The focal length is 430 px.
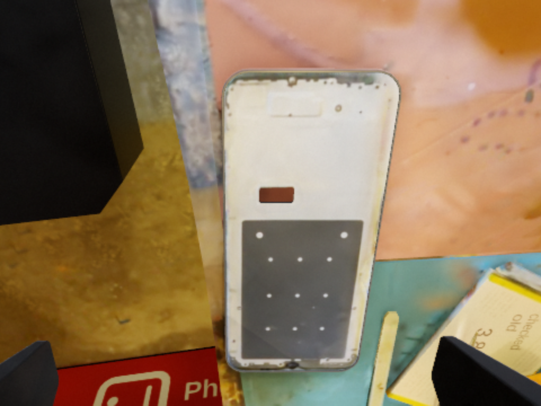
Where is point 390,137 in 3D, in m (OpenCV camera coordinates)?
(0.048, -0.026, 0.175)

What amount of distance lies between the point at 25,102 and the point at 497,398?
81.7cm

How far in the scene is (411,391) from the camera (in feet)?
0.793

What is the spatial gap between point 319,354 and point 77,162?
68.7 centimetres

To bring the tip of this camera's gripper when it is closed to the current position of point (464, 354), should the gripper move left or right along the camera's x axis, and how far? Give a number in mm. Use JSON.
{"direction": "right", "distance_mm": 48}

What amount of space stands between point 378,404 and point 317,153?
157 mm

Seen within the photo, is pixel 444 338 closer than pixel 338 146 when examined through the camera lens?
Yes

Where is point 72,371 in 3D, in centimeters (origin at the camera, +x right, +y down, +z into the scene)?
(-61.1, 52.1, 127.8)

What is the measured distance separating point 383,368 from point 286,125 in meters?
0.146

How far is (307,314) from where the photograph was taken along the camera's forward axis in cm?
21.0

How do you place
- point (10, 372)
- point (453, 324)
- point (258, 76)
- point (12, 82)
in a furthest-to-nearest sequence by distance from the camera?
point (12, 82)
point (453, 324)
point (258, 76)
point (10, 372)

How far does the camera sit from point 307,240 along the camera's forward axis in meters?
0.193

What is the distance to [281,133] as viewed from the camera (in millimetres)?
171

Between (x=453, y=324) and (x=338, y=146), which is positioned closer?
(x=338, y=146)

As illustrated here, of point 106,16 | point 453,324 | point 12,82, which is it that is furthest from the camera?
point 106,16

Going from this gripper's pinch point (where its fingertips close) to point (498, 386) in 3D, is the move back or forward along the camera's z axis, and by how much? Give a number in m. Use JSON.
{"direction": "back", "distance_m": 0.021}

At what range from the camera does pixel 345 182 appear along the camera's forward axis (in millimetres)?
182

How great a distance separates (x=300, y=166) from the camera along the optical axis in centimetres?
17.7

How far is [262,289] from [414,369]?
99 millimetres

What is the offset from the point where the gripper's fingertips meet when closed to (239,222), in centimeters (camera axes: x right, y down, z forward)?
(-0.7, -3.0, 8.1)

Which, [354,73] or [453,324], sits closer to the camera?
[354,73]

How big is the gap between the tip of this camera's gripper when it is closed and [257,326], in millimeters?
109

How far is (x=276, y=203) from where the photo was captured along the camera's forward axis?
0.184 m

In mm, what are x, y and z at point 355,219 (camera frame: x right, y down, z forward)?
(37, 7, 190)

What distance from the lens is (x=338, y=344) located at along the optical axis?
0.722ft

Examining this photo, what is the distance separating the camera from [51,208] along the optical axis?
2.638 feet

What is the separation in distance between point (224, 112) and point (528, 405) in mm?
129
